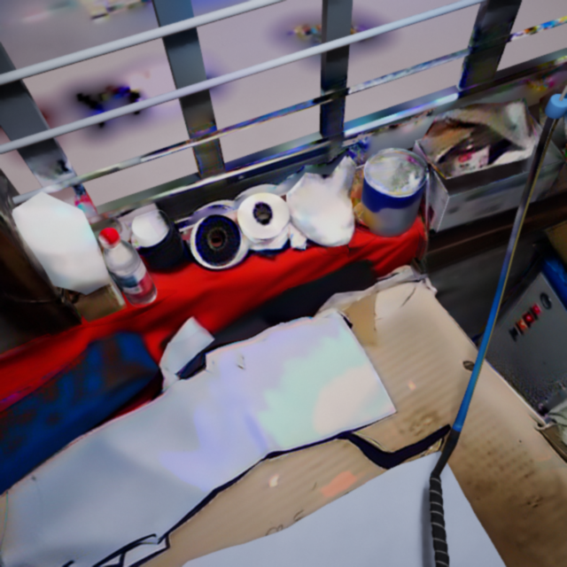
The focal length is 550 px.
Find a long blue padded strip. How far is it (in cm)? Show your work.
Location: (103, 394)
Endpoints: (43, 384), (81, 433)
Size in pixels = √((81 − 43)² + (433 − 384)²) = 62 px
Actual size ≈ 11.9 cm
Depth = focal length × actual size / size in pixels = 550 × 11.9 / 62 = 105.6 cm
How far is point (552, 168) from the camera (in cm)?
105.7
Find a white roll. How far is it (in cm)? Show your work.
Location: (264, 222)
Endpoints: (263, 193), (263, 246)
Size in pixels = 246 − 193 = 53 px
Actual size ≈ 11.0 cm
Depth = focal length × actual size / size in pixels = 550 × 11.0 / 53 = 114.2 cm
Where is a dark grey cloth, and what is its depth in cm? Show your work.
Location: (299, 303)
Endpoints: (202, 349), (373, 273)
Size in pixels = √((373 − 202)² + (349 − 273)²) = 187 px
Actual size ≈ 40.4 cm
Depth = focal length × actual size / size in pixels = 550 × 40.4 / 187 = 118.8 cm
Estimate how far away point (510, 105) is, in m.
1.10
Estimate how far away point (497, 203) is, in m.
1.10
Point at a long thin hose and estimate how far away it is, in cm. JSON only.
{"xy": [438, 521], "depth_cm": 87.3}
